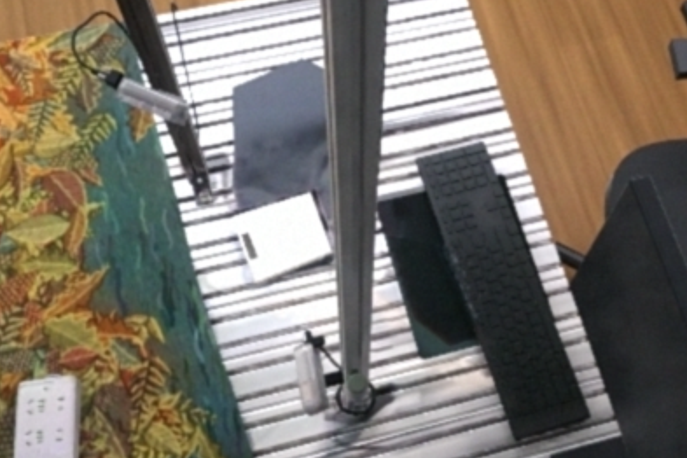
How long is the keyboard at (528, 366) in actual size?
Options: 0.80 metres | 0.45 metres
0.45 metres
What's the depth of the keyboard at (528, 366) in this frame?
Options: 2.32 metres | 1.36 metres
1.36 metres
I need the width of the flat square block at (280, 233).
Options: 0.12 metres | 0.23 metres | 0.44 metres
0.12 metres
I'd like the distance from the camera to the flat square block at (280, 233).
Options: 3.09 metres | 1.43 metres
1.43 metres
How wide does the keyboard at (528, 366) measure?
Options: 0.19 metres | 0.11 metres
0.11 metres
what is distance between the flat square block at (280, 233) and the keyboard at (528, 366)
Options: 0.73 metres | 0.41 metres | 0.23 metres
0.41 metres
